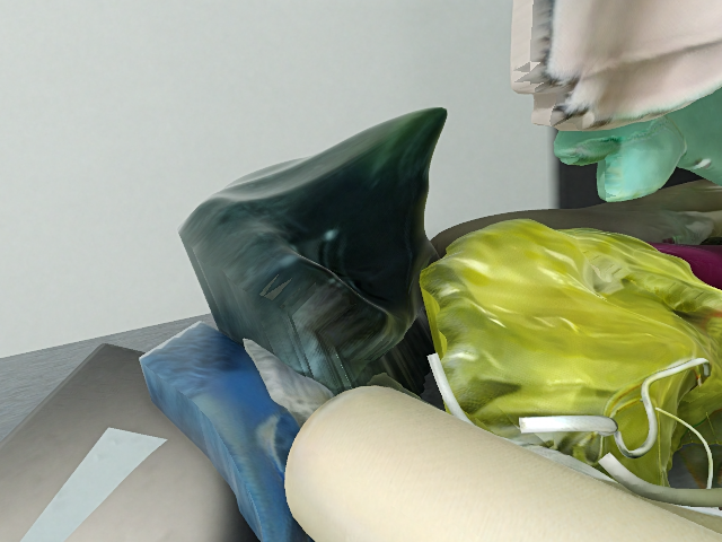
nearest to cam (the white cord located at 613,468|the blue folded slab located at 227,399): The white cord.
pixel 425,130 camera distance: 22cm.
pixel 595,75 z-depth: 19cm.
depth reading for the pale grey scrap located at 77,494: 18cm.
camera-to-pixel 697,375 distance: 21cm.
